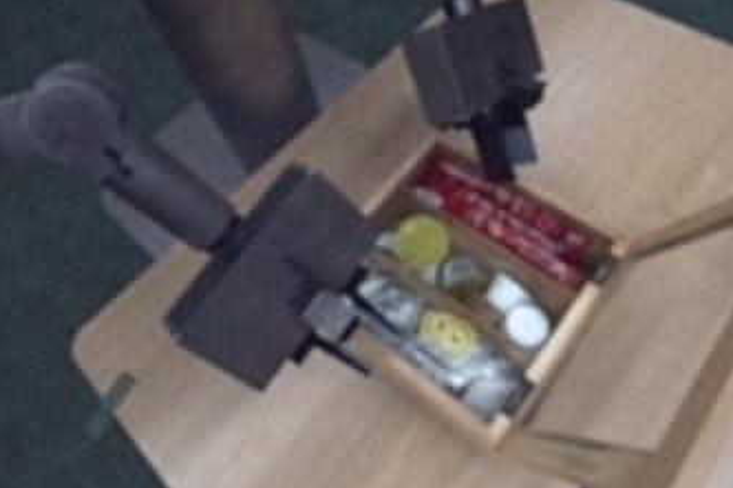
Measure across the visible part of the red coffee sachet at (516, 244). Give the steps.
True size ~ 14.1 cm
Opposite edges: (450, 201), (573, 282)
Apparent size = sqrt((573 - 450)**2 + (282 - 201)**2) = 147 px
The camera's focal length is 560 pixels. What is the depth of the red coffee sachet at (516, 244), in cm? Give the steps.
Distance = focal length * true size / apparent size = 560 * 14.1 / 147 = 53.7 cm
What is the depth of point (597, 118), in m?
0.686
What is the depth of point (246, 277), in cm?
39.3
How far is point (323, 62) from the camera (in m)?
1.154
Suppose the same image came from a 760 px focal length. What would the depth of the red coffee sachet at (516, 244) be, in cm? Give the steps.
Distance = focal length * true size / apparent size = 760 * 14.1 / 147 = 72.9 cm
